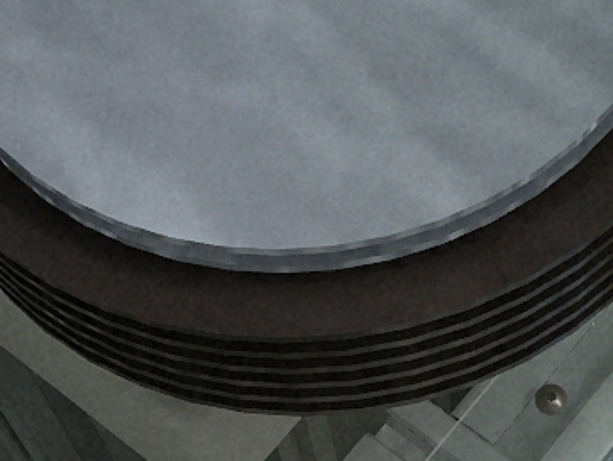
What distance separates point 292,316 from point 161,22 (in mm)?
83

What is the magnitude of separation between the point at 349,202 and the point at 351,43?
0.048 metres

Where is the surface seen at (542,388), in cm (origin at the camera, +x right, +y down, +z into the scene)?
(6.9, 4.6, 55.4)

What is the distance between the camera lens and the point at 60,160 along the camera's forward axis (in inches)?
16.59

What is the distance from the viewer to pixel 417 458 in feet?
1.851

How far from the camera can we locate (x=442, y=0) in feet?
1.461

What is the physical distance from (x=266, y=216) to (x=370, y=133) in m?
0.034

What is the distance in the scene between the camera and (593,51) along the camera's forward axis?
42.3 centimetres

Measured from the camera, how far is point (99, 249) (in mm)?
426

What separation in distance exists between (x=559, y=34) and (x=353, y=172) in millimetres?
57

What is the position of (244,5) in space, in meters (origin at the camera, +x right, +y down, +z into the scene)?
(-0.015, -0.053, 0.450)

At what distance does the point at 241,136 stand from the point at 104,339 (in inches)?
2.26

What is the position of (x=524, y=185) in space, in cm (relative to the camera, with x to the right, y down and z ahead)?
(4.7, -1.0, 41.5)

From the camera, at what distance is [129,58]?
0.446m

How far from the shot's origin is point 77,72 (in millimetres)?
440

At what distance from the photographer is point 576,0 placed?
43.4 centimetres

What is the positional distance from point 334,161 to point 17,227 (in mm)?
73

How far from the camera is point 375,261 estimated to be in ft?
1.351
